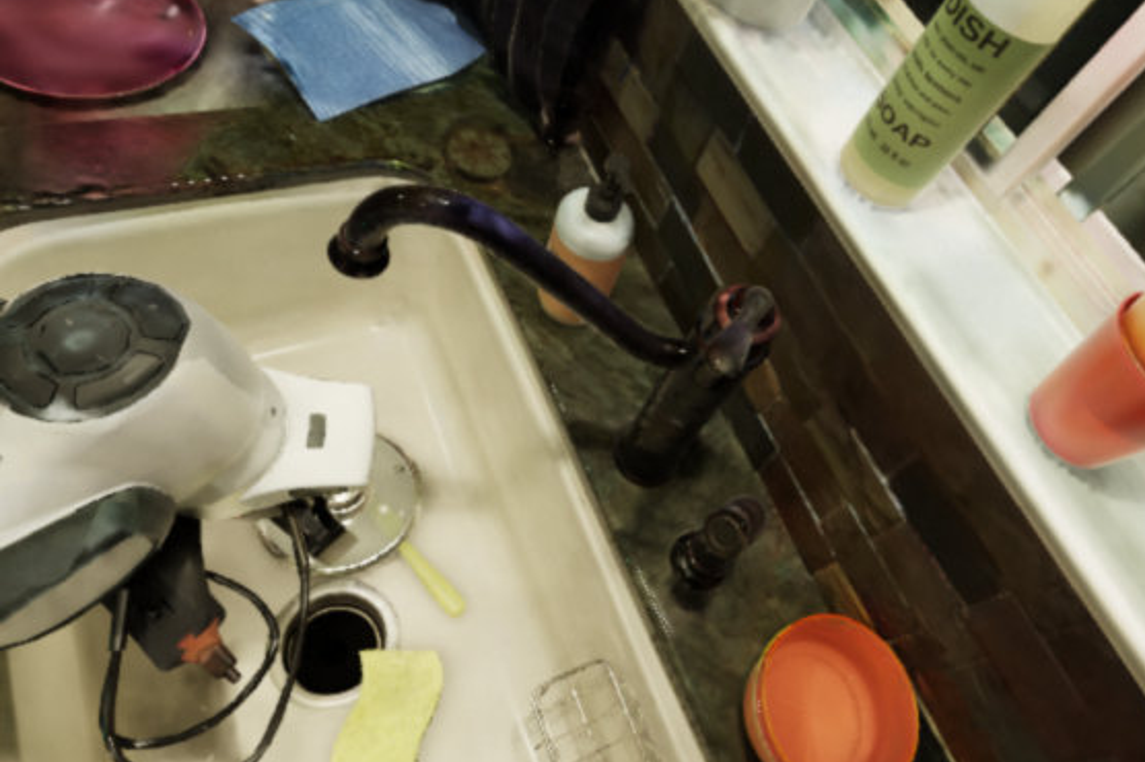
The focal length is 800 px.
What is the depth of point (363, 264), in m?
0.46
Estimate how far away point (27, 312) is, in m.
0.32
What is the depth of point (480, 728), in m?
0.73
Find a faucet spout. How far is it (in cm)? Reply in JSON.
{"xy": [371, 219], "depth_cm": 42.9}
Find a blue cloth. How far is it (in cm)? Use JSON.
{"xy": [414, 40], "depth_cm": 84.1}
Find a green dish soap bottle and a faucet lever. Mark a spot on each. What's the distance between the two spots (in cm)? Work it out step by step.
Green dish soap bottle: pixel (989, 1), depth ≈ 40.6 cm
Faucet lever: pixel (752, 326), depth ≈ 42.3 cm
Gap in the image plane ≈ 20.4 cm
Depth gap = 42.3 - 40.6 = 1.7 cm
Distance = √(gap in the image plane² + depth gap²) = √(20.4² + 1.7²) = 20.5 cm
